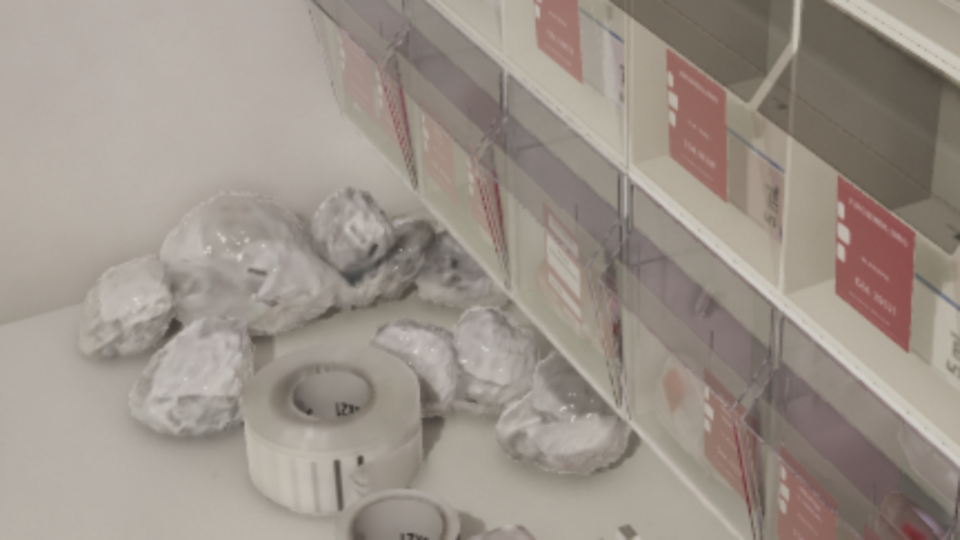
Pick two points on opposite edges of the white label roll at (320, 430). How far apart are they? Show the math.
Real size ≈ 15.9 cm
Edge pixels: (245, 430), (422, 430)
Size in pixels = 422 − 245 = 177 px
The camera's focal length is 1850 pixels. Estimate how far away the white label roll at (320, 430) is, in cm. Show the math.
Distance = focal length × real size / size in pixels = 1850 × 15.9 / 177 = 166.2 cm
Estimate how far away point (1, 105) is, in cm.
181.9
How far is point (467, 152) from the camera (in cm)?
158.3
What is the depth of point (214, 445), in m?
1.75
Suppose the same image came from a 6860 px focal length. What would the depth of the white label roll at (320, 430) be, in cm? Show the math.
Distance = focal length × real size / size in pixels = 6860 × 15.9 / 177 = 616.2 cm
